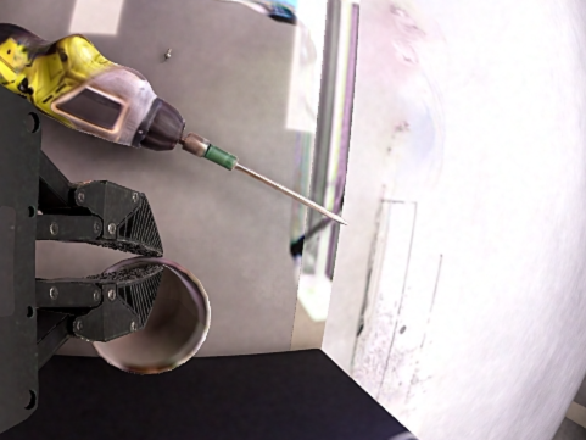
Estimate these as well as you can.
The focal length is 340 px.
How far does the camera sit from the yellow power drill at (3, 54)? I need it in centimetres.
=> 14.9
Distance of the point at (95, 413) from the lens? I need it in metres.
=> 0.183
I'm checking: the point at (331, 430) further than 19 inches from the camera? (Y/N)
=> N
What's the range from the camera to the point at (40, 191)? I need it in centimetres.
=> 9.5
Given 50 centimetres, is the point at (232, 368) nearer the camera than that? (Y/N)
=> Y
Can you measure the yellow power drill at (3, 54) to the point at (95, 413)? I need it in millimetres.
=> 258
